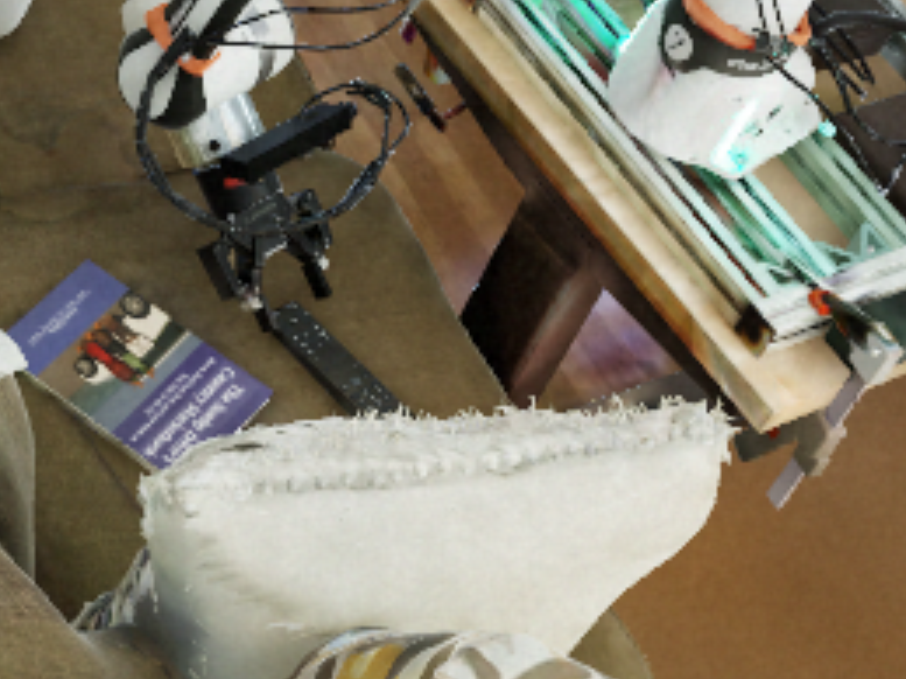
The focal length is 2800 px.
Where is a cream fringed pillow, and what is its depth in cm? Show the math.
Location: (491, 523)
Edge pixels: (143, 631), (727, 427)
Size in the image = sqrt((727 - 143)^2 + (631 - 427)^2) = 619 px
True size: about 49.1 cm
Distance from the camera = focal length * true size / size in the image = 2800 * 49.1 / 619 = 222.1 cm
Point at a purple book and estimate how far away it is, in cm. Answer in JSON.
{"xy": [148, 376], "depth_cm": 268.1}
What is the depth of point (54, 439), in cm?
261.6
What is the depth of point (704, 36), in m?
2.558
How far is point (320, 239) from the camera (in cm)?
275.8
